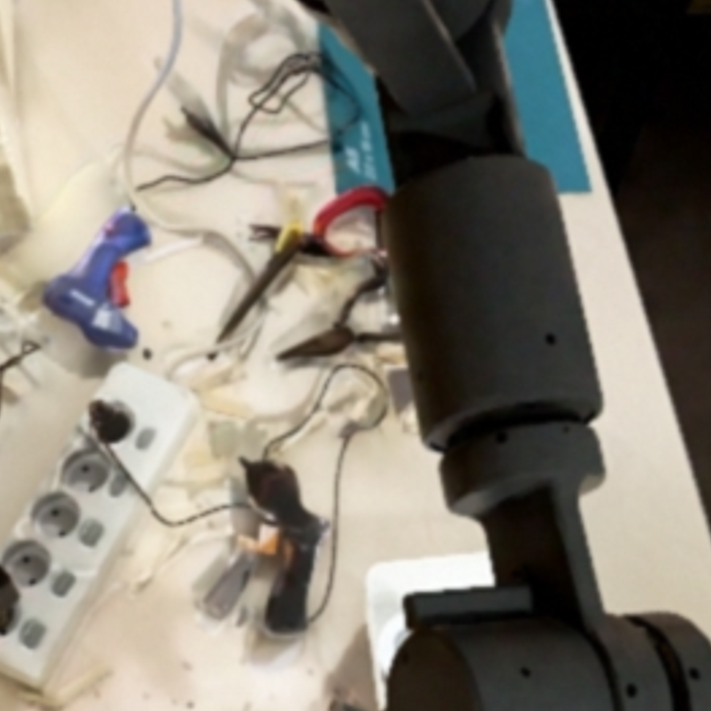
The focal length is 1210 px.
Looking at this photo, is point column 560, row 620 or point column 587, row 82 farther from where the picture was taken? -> point column 587, row 82
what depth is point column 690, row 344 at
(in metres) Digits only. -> 1.906
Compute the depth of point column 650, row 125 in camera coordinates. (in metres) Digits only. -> 2.132
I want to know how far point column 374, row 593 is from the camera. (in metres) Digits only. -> 0.854
